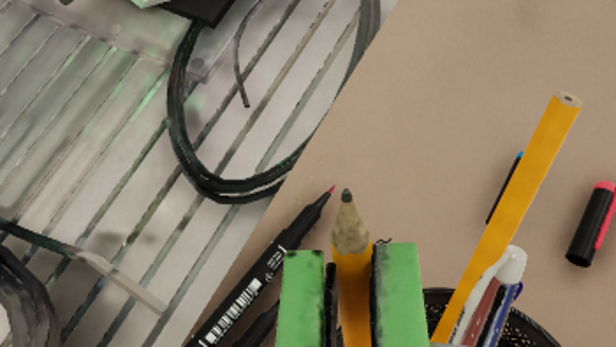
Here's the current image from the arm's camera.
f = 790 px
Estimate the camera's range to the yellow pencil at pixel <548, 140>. 190 mm
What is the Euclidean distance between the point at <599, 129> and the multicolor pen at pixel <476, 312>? 175 mm
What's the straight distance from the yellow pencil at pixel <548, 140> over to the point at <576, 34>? 223 mm
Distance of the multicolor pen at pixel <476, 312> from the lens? 224 mm
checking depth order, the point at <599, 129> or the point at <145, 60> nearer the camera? the point at <599, 129>
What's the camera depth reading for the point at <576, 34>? 391 mm
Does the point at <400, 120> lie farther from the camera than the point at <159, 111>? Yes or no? no
